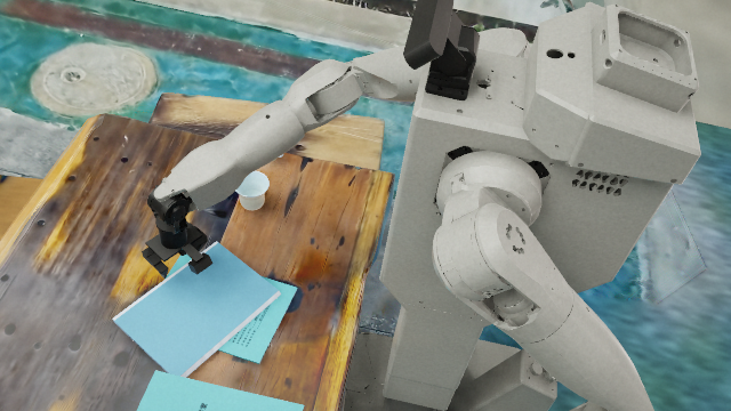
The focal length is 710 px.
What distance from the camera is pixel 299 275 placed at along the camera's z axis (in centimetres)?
166.5

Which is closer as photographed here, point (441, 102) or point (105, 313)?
point (441, 102)

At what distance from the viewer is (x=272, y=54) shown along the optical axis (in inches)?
129.92

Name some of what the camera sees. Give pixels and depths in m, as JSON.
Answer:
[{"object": "light blue booklet", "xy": [213, 303], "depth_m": 1.582}, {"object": "teal booklet", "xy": [258, 339], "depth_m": 1.540}]

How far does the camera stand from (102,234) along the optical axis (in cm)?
168.2

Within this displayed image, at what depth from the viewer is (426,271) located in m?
1.252

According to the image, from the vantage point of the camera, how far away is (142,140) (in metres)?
1.893

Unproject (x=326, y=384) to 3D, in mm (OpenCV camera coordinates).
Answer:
(-83, 377, 1486)

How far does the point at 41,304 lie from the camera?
1.540 m

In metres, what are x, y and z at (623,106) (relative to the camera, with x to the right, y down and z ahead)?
(0.334, -0.128, 0.915)

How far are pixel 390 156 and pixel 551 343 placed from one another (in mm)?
1980

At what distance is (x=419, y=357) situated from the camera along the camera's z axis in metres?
1.474

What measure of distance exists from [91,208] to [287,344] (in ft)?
1.992

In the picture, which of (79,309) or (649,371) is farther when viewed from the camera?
(649,371)

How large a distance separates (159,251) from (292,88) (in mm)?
452

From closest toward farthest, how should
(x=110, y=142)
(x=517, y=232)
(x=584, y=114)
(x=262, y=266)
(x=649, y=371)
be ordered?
(x=584, y=114) < (x=517, y=232) < (x=262, y=266) < (x=110, y=142) < (x=649, y=371)

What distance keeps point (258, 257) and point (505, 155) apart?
33.12 inches

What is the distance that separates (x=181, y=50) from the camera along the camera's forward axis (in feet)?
10.658
